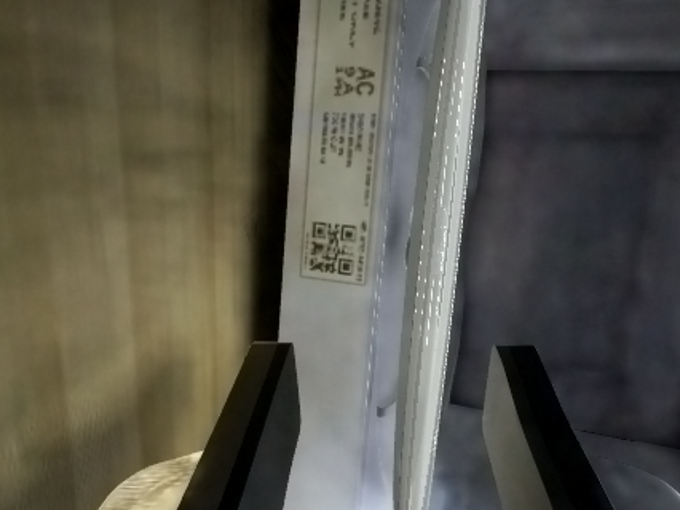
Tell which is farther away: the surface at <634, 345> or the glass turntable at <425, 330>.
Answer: surface at <634, 345>
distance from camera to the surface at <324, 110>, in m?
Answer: 0.139
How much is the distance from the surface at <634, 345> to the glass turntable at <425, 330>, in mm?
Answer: 357
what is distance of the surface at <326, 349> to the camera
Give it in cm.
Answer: 14.3
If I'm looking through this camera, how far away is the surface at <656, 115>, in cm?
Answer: 32.3
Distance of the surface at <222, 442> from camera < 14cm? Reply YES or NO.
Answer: YES
